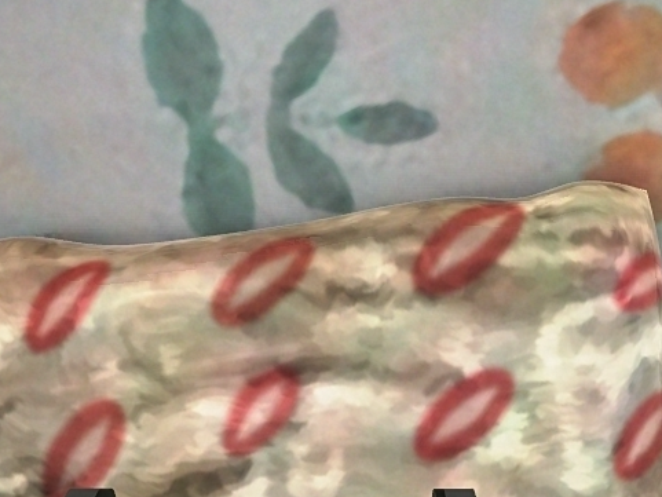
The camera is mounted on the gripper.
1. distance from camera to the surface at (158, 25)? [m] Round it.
0.19 metres
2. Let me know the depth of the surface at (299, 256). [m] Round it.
0.17 metres
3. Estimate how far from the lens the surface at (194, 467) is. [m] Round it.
0.18 metres
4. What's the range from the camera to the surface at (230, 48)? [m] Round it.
0.19 metres
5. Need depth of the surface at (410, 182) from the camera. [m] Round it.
0.19 metres
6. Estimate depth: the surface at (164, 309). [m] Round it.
0.17 metres
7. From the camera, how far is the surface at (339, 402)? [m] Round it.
0.17 metres
